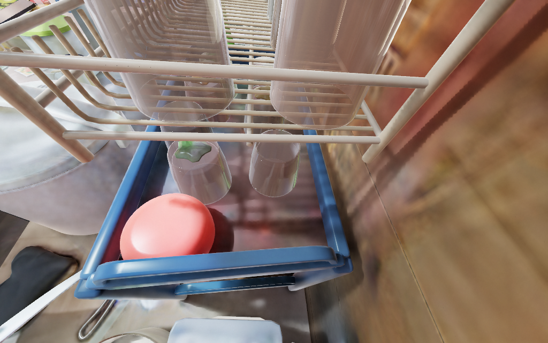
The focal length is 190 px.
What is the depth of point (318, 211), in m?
0.232
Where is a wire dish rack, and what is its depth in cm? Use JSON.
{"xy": [478, 24], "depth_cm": 7.6}
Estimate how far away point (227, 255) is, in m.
0.138
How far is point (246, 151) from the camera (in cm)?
27.7
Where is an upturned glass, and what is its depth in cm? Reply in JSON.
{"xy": [267, 172], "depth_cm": 20.4}
